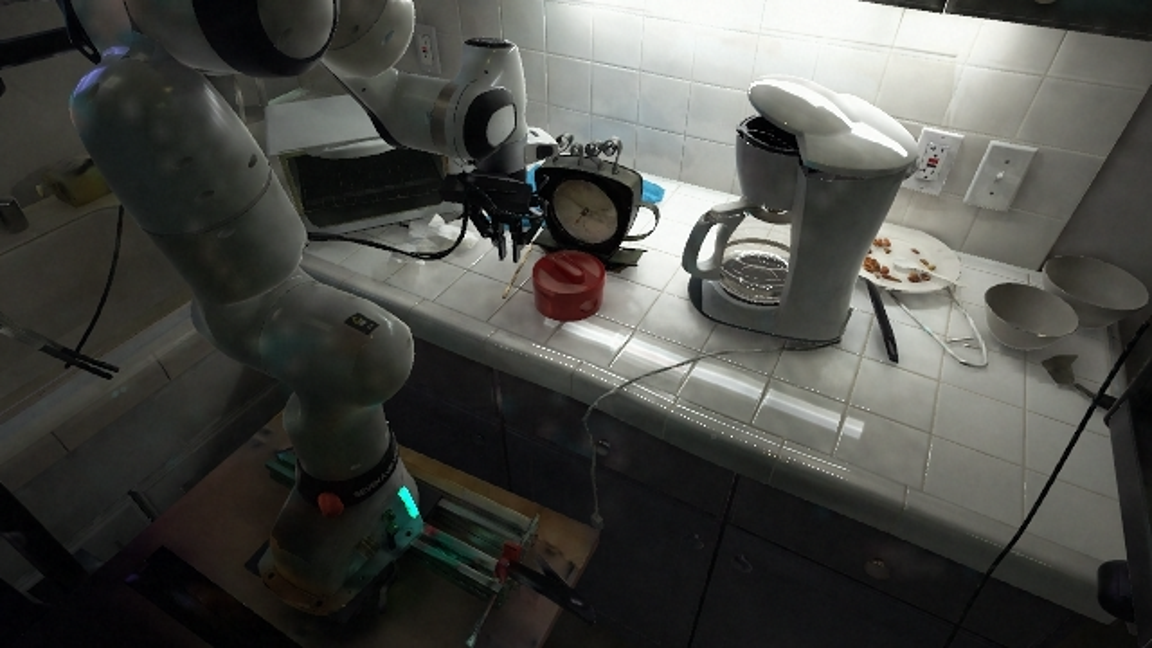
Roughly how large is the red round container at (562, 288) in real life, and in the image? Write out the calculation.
Actual size ~ 11.6 cm
Edges: (532, 286), (604, 286)
Size in pixels = 604 - 532 = 72 px
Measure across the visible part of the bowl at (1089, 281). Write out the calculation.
Actual size ~ 14.5 cm
Edges: (1063, 255), (1123, 318)
Size in pixels = sqrt((1123 - 1063)**2 + (318 - 255)**2) = 87 px
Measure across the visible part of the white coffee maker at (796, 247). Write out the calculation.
Actual size ~ 35.7 cm
Edges: (769, 336), (844, 93)
Size in pixels = sqrt((844 - 769)**2 + (336 - 93)**2) = 254 px
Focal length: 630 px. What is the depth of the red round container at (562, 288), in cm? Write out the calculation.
Distance from the camera = focal length * actual size / size in pixels = 630 * 11.6 / 72 = 101.5 cm
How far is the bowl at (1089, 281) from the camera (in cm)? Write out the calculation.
Distance from the camera = focal length * actual size / size in pixels = 630 * 14.5 / 87 = 105.0 cm
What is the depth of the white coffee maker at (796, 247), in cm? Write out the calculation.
Distance from the camera = focal length * actual size / size in pixels = 630 * 35.7 / 254 = 88.5 cm
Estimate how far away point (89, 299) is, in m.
1.327
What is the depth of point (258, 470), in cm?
99.1
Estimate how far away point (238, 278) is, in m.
0.527
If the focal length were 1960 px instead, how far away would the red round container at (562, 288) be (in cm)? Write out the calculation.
Distance from the camera = focal length * actual size / size in pixels = 1960 * 11.6 / 72 = 315.8 cm
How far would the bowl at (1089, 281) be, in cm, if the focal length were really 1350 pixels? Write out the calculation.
Distance from the camera = focal length * actual size / size in pixels = 1350 * 14.5 / 87 = 225.0 cm
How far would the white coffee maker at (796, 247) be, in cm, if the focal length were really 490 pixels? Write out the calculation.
Distance from the camera = focal length * actual size / size in pixels = 490 * 35.7 / 254 = 68.9 cm
